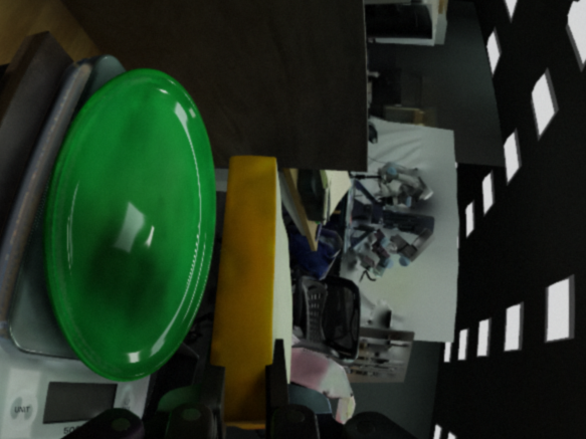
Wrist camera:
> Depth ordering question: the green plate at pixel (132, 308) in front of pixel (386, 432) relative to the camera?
no
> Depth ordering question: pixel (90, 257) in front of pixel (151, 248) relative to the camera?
yes
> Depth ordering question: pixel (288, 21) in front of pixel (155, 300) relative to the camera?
no
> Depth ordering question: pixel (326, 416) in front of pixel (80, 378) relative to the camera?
yes
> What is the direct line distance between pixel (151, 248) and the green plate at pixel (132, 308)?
3.6 centimetres
